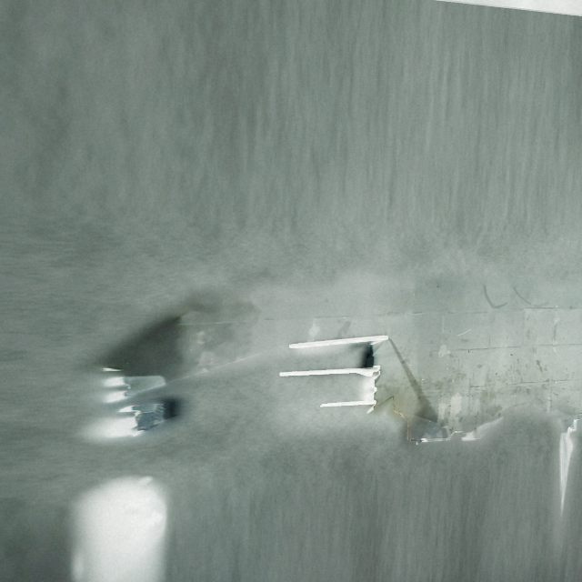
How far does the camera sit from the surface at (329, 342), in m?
The camera is 3.91m from the surface at (329, 342).
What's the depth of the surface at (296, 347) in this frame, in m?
3.86m from the camera.
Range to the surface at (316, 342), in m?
3.91m or so.
